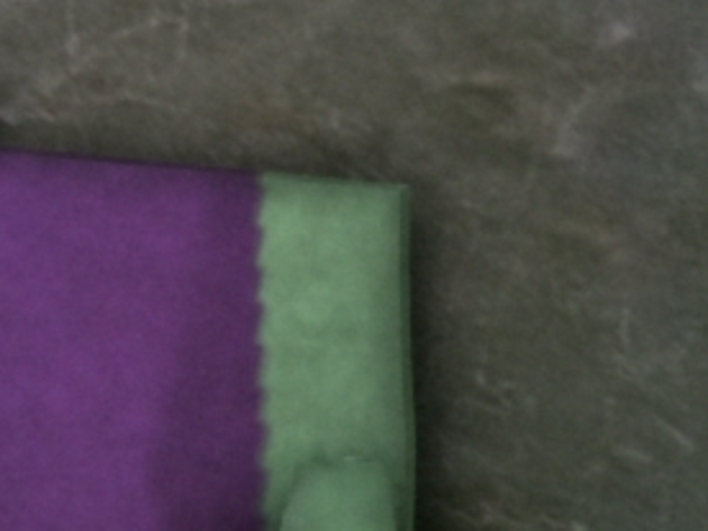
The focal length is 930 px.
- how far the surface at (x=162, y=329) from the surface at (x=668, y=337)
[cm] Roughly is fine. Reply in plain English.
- Somewhere around 6 centimetres.
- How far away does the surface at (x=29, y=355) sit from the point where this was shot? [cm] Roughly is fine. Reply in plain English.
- Close to 10 centimetres.
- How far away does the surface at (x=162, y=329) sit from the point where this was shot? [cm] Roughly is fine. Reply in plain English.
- It's 10 centimetres away.
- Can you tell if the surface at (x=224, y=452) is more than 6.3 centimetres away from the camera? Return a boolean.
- True
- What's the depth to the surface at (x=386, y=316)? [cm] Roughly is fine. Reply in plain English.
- 10 centimetres, roughly.
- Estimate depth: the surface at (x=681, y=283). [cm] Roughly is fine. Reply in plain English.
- 11 centimetres, roughly.
